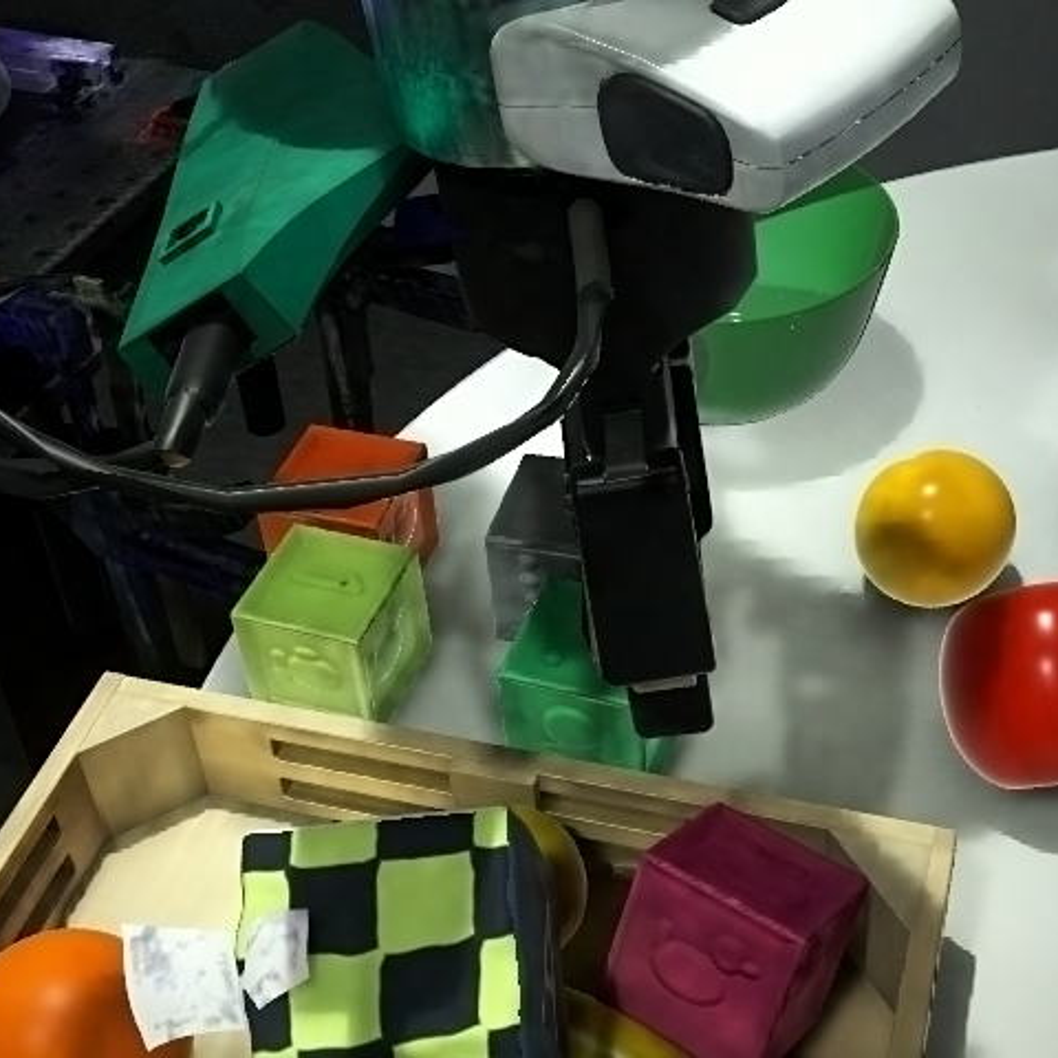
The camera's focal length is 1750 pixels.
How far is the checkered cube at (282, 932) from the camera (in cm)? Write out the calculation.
True size: about 12.1 cm
Edges: (121, 932), (559, 932)
Size in pixels = 559 - 121 = 438 px
Distance from the camera = focal length * true size / size in pixels = 1750 * 12.1 / 438 = 48.3 cm
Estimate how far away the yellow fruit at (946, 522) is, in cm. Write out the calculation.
True size: about 6.2 cm
Edges: (861, 565), (1009, 491)
Size in pixels = sqrt((1009 - 861)^2 + (565 - 491)^2) = 165 px
Distance from the camera = focal length * true size / size in pixels = 1750 * 6.2 / 165 = 65.8 cm
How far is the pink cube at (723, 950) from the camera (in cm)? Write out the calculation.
True size: about 7.5 cm
Edges: (683, 1052), (772, 829)
Size in pixels = sqrt((772 - 683)^2 + (1052 - 829)^2) = 240 px
Distance from the camera = focal length * true size / size in pixels = 1750 * 7.5 / 240 = 54.7 cm
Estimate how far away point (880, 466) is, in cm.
76.0
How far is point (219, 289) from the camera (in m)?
0.360
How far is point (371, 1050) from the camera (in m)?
0.447
